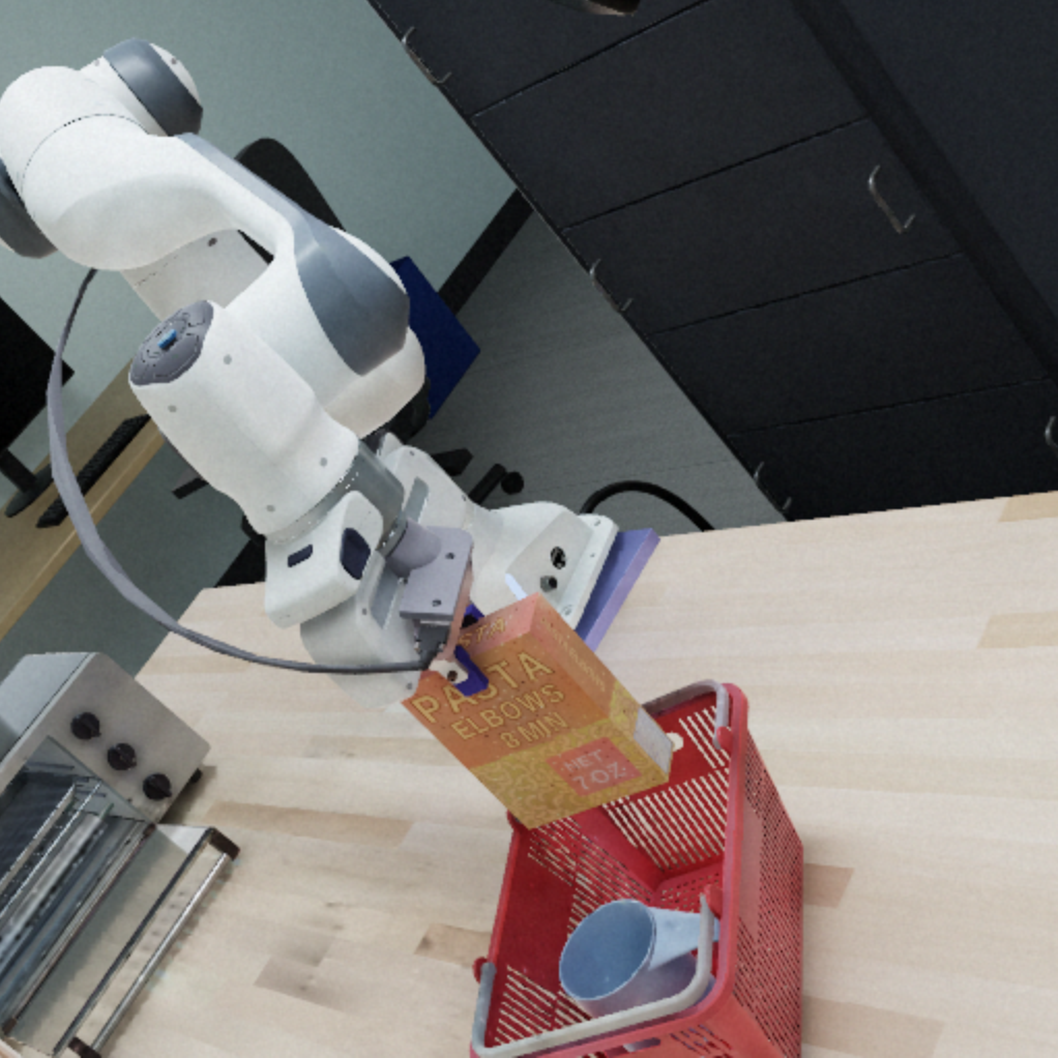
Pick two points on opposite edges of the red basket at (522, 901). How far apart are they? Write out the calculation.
Actual size: about 21.4 cm
Edges: (505, 868), (802, 868)
Size in the image = 802 - 505 = 297 px
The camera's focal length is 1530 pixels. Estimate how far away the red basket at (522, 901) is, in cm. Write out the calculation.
Depth = focal length * actual size / size in the image = 1530 * 21.4 / 297 = 110.2 cm
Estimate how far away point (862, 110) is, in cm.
133.8
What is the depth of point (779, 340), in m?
1.611
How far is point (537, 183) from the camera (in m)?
1.633
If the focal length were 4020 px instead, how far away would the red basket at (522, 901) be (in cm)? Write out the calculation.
Depth = focal length * actual size / size in the image = 4020 * 21.4 / 297 = 289.7 cm
